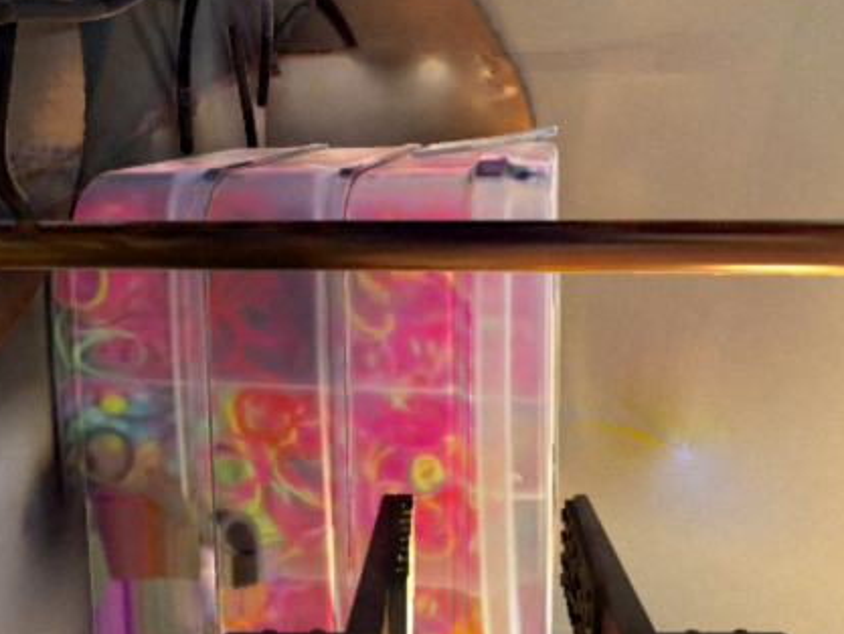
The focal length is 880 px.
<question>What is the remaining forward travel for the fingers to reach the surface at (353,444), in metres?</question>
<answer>0.038</answer>
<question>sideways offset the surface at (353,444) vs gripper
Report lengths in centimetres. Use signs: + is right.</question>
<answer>-3.5</answer>
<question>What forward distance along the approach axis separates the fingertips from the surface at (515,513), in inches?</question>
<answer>1.1</answer>
